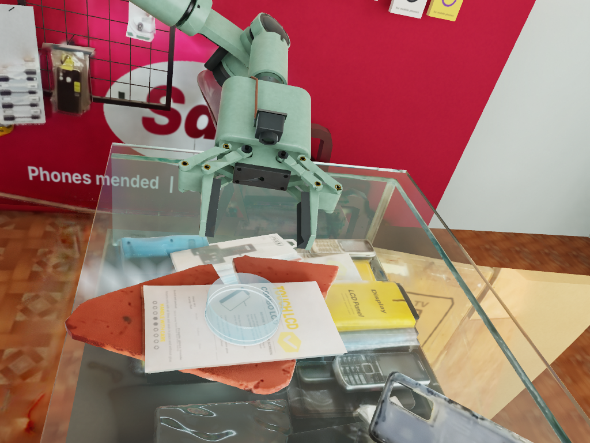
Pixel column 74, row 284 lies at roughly 1747mm from the camera.
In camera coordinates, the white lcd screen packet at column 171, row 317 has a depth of 399mm.
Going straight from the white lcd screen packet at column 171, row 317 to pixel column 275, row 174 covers 159mm.
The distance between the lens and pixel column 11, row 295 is 1647mm.
